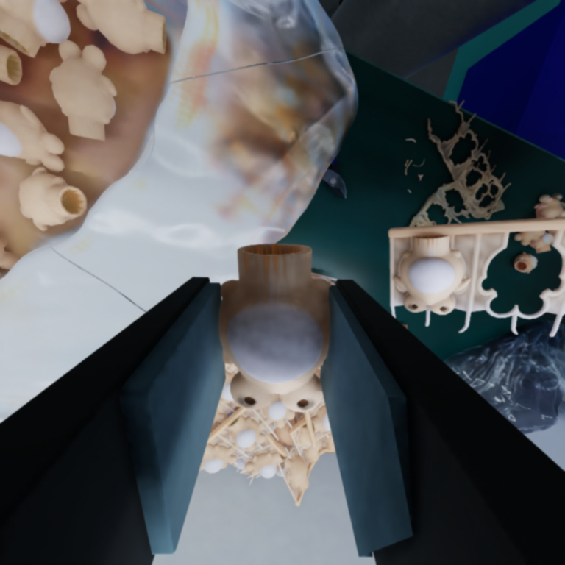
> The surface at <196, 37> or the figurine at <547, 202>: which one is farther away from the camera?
My answer is the figurine at <547, 202>.
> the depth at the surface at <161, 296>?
It's 17.5cm away.
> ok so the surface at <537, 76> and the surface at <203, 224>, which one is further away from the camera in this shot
The surface at <537, 76> is further.
